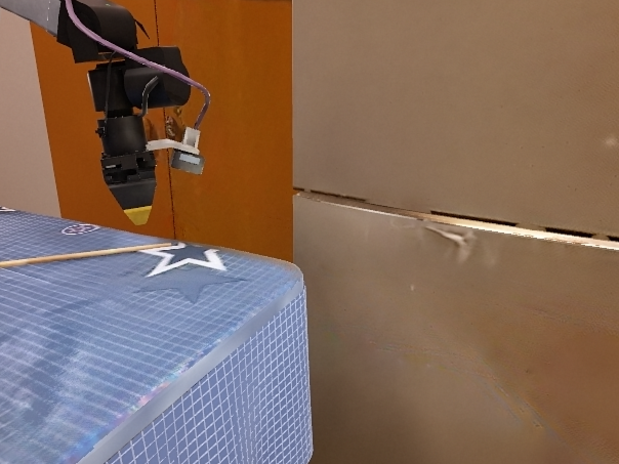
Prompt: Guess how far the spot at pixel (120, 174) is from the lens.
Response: 0.694 m

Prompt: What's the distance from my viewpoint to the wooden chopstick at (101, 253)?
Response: 0.761 m

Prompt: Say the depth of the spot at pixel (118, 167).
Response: 0.703 m

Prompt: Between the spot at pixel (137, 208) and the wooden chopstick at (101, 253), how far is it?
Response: 0.110 m

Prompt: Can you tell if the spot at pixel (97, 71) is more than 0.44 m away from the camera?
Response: yes

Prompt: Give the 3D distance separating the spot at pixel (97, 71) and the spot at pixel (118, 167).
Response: 0.121 m

